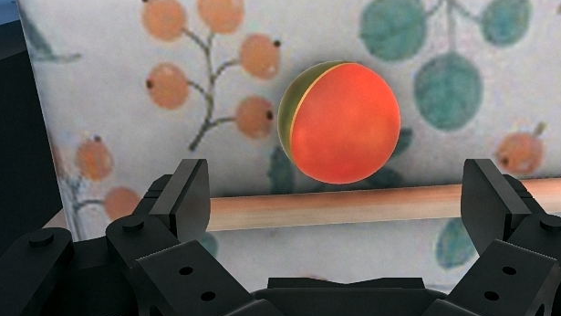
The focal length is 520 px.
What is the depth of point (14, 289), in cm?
10.0
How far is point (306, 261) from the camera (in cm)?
27.0
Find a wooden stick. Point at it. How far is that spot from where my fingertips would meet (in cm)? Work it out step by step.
Where the fingertips would meet: pixel (335, 179), depth ≈ 17.1 cm
Wooden stick: pixel (411, 205), depth ≈ 24.0 cm
Ahead = object depth - fingertip depth = 24.0 - 17.1 = 6.9 cm
Right of the fingertips ≈ 3.7 cm
Down from the fingertips ≈ 2.2 cm
Distance = sqrt(ahead^2 + right^2 + down^2) = sqrt(6.9^2 + 3.7^2 + 2.2^2) = 8.1 cm
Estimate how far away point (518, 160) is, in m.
0.24
